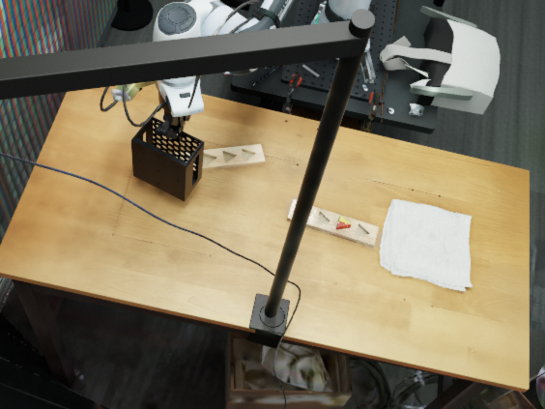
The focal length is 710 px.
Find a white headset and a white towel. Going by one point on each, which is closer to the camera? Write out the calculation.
White headset: at (461, 66), depth ~ 197.9 cm
White towel: at (444, 248), depth ~ 167.9 cm
Compare the depths: 167.9 < 197.9
Answer: white towel
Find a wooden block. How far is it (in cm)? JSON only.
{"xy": [325, 219], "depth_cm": 165.8}
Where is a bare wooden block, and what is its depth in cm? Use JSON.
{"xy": [233, 153], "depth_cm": 172.2}
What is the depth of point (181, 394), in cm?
230.4
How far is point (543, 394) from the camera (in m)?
2.234
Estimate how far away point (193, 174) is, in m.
1.635
